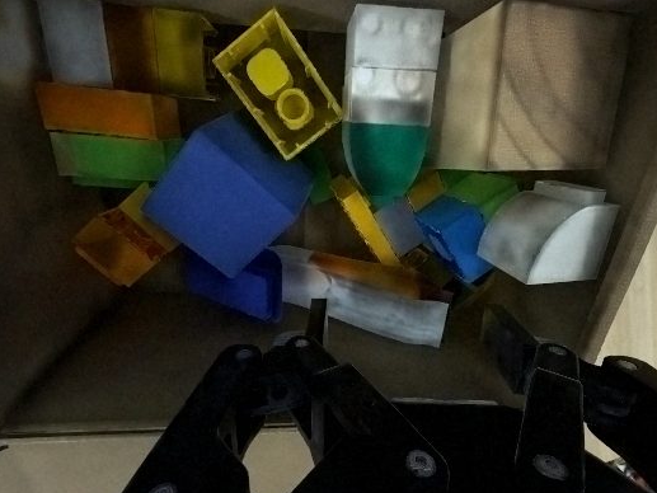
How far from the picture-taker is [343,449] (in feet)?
0.247

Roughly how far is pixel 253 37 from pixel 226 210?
0.232ft

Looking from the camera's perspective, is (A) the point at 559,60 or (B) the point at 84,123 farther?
(B) the point at 84,123

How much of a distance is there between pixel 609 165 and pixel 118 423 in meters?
0.207

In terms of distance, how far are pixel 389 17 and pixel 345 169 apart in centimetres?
8.6

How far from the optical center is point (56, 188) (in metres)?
0.160

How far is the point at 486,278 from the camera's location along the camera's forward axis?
19.3cm

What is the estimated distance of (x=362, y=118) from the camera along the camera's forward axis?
129 mm

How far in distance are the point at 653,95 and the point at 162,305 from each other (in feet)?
0.801

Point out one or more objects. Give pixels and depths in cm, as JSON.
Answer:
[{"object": "white curved brick", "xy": [563, 245], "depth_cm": 11.5}, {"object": "wooden block", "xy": [567, 83], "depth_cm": 11.0}, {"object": "yellow brick", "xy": [301, 94], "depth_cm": 13.8}, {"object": "blue cube", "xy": [235, 168], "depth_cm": 13.4}, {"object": "snack bar", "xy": [385, 310], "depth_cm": 17.4}]

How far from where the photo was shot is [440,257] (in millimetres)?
180

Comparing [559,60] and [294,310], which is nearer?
[559,60]

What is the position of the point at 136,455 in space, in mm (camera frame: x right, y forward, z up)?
(-76, 134, -83)

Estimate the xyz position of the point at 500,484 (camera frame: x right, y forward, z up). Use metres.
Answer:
(0.035, 0.066, -0.049)

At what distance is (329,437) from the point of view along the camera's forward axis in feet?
0.304

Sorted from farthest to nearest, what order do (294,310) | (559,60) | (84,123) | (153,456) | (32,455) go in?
(294,310)
(84,123)
(32,455)
(559,60)
(153,456)

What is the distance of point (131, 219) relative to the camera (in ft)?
0.567

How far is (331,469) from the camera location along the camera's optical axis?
0.230ft
